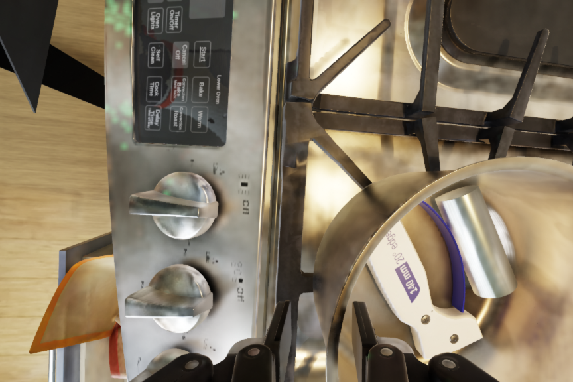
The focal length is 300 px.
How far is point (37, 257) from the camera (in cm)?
103.1
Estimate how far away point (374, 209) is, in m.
0.154
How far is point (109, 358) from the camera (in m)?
0.853
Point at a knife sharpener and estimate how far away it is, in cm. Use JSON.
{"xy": [395, 259], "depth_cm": 21.0}
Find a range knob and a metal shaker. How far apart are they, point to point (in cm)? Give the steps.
Range knob: pixel (172, 298), depth ≈ 21.4 cm
Metal shaker: pixel (485, 272), depth ≈ 21.1 cm
Offset in the image plane ≈ 22.4 cm
Depth offset = 21.4 - 21.1 = 0.3 cm
Distance = √(offset in the image plane² + depth offset²) = √(22.4² + 0.3²) = 22.4 cm
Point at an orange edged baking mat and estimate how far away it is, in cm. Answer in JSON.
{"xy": [89, 290], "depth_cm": 76.5}
